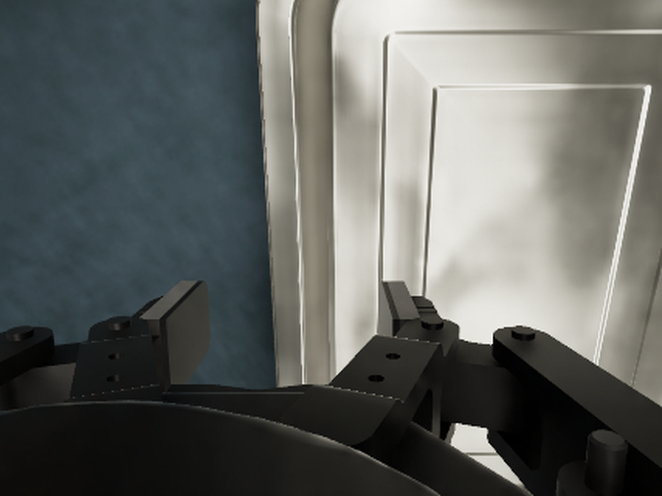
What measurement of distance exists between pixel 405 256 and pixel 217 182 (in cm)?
7.6

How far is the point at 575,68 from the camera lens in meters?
0.18

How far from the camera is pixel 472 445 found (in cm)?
24.5

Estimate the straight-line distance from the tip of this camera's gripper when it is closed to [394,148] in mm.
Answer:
74

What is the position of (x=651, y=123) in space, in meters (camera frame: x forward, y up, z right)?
(0.191, 0.044, 0.113)

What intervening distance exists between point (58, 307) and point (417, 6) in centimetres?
18.0

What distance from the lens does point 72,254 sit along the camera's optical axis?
0.22 meters

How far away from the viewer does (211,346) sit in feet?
0.76

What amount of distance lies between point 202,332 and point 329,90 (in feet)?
0.30

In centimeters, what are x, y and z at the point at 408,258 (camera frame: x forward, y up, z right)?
(21.2, -0.4, 3.0)

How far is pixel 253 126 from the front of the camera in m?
0.20

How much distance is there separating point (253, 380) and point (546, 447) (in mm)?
161

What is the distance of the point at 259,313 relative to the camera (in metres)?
0.23

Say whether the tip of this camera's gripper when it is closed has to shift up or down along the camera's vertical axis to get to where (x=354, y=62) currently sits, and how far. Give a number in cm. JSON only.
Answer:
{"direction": "up", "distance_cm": 8.3}

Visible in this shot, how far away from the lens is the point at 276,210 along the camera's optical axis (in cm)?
18.9

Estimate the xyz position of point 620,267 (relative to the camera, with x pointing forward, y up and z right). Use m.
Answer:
(0.211, -0.008, 0.112)

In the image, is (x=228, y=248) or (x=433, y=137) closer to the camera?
(x=433, y=137)

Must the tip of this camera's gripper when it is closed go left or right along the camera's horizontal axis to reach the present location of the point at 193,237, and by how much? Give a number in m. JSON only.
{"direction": "left", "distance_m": 0.042}

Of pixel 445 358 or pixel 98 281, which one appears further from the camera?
pixel 98 281

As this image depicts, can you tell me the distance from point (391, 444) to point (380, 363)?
0.02m

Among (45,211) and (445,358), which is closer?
(445,358)

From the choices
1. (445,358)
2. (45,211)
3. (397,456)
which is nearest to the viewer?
(397,456)

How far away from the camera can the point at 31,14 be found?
0.19 meters

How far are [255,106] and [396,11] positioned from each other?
0.189 feet

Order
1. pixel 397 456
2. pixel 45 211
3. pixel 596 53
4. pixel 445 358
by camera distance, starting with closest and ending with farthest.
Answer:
1. pixel 397 456
2. pixel 445 358
3. pixel 596 53
4. pixel 45 211

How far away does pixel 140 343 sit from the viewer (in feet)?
0.32

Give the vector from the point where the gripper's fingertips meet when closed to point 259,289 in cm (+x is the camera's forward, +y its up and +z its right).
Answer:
(5.9, 0.4, -1.7)
